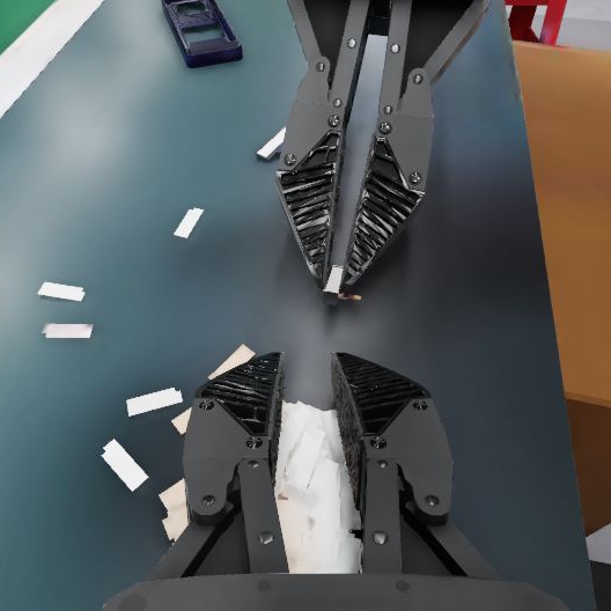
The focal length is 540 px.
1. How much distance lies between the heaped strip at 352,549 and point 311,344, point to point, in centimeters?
Around 9.1 cm, point to point.
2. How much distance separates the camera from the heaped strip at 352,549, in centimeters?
I'd estimate 19.7 cm.
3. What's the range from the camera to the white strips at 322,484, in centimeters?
Maybe 20.9 cm.
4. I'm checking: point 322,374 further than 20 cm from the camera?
Yes
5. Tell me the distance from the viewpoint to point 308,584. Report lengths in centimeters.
Its depth is about 9.4 cm.
